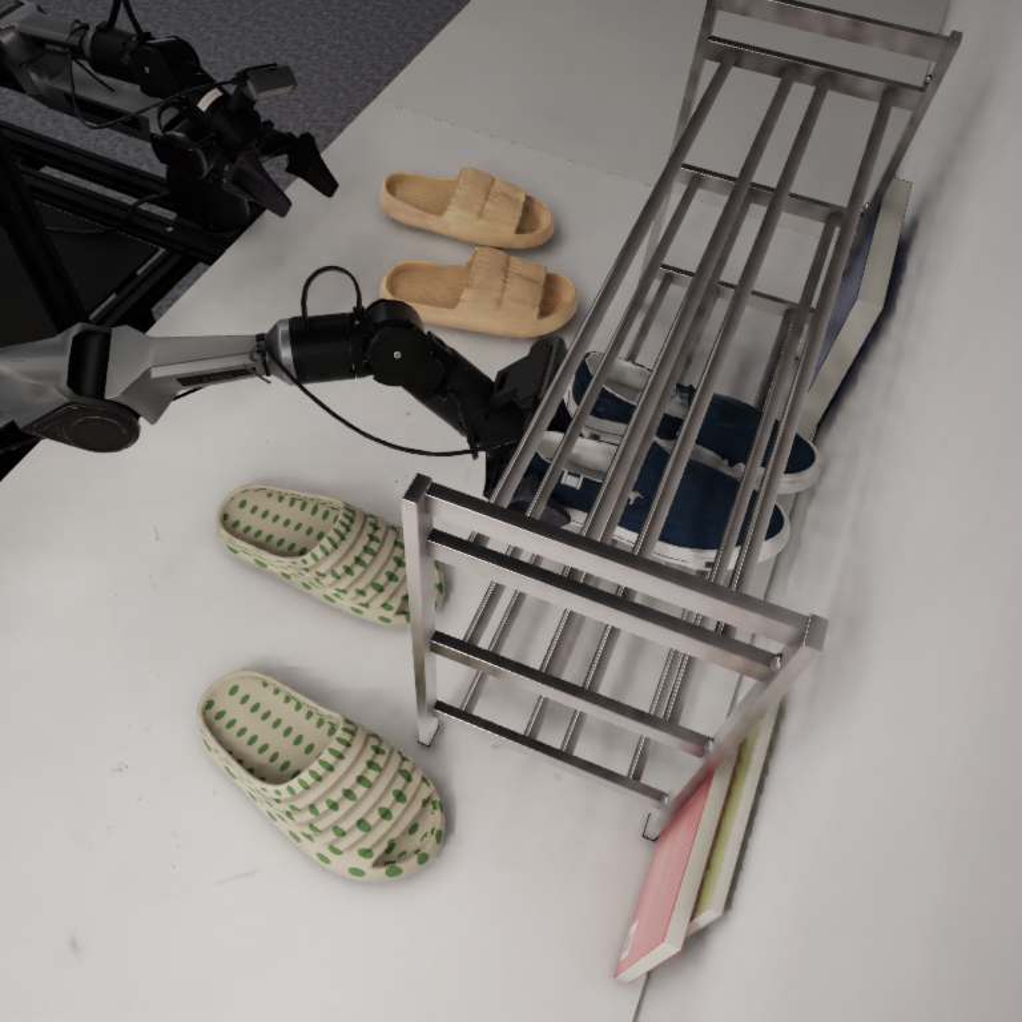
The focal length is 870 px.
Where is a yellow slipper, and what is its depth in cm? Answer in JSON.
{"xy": [491, 280], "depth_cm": 107.2}
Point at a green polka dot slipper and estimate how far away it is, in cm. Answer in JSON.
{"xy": [366, 809], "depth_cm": 71.7}
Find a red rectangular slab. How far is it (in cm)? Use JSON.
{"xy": [680, 836], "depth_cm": 64.2}
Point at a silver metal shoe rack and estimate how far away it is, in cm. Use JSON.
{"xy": [671, 586], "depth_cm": 44.7}
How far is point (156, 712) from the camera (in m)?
0.812
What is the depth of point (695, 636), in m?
0.482
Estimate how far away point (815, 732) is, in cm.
49.0
